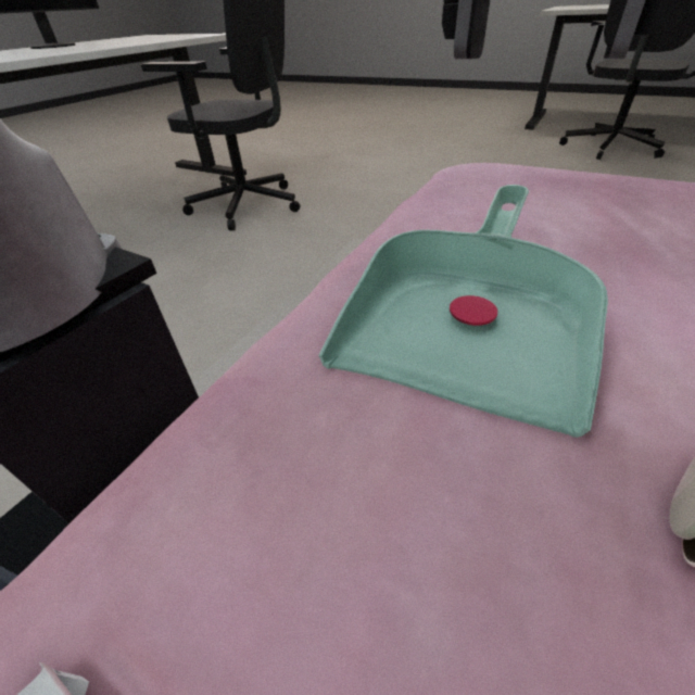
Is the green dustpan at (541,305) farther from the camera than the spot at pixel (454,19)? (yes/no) yes
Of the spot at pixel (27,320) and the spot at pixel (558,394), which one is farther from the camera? spot at pixel (27,320)
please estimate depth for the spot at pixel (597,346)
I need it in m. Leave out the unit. 0.200
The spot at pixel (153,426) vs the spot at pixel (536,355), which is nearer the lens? spot at pixel (536,355)
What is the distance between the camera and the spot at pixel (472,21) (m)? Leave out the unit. 0.146
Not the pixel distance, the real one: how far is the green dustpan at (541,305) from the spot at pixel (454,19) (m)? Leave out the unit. 0.169
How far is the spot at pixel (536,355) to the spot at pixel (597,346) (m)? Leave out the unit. 0.030
